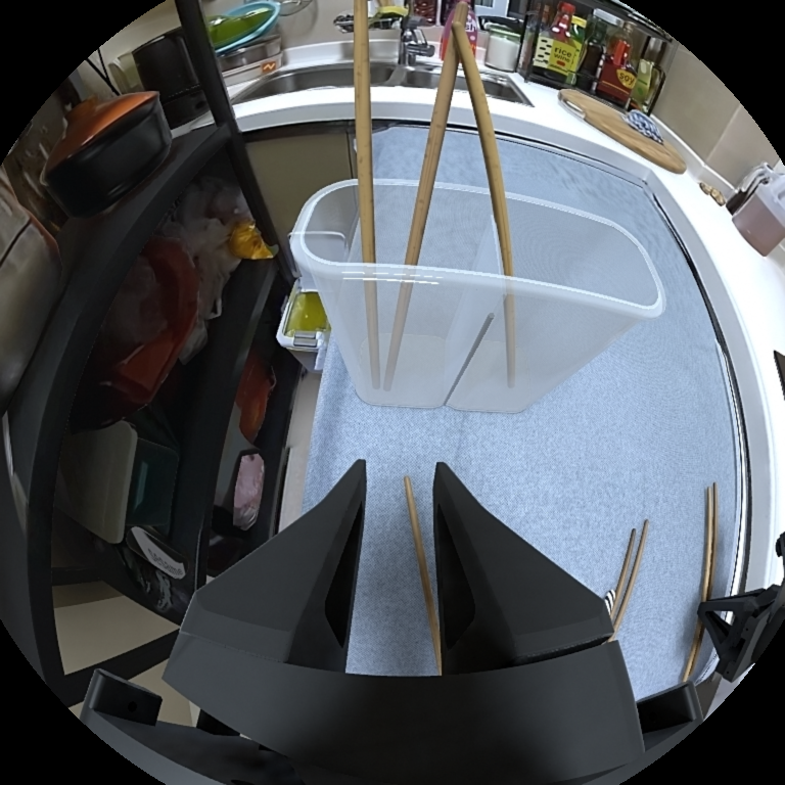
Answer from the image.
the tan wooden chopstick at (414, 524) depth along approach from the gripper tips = 5.3 cm
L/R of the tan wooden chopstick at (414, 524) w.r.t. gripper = right
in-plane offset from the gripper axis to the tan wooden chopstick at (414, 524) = 1.1 cm to the right, 10.4 cm down
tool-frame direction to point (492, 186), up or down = up
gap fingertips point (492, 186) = 12.0 cm
